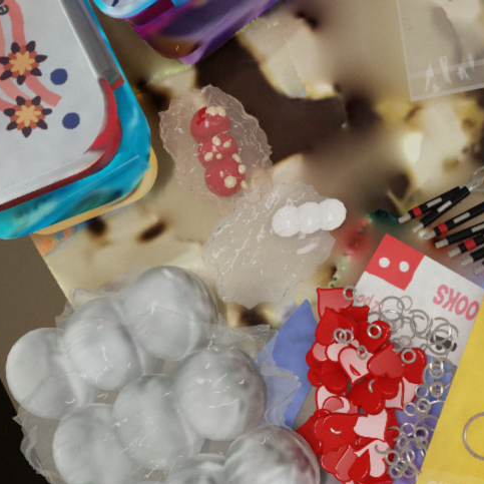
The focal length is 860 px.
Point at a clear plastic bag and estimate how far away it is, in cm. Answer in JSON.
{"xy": [220, 161], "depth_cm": 58.1}
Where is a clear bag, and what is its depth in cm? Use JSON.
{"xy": [253, 251], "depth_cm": 59.4}
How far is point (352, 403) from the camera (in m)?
0.57
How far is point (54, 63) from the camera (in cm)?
51.7
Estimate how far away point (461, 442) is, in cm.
55.7
